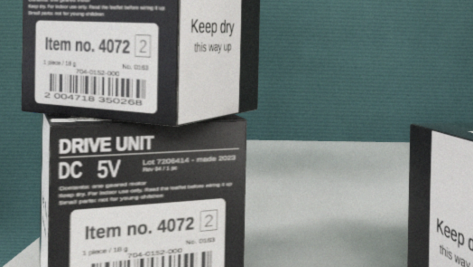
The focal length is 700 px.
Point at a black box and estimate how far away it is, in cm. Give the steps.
Pixel: (88, 11)
Opposite edges: (22, 25), (259, 28)
Size in pixels = sqrt((259 - 22)^2 + (28 - 25)^2) = 237 px
Physical size: about 7.3 cm
Depth = focal length * physical size / size in pixels = 700 * 7.3 / 237 = 21.6 cm
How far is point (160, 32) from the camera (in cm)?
19.2
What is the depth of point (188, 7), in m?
0.19
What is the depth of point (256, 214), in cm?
30.5
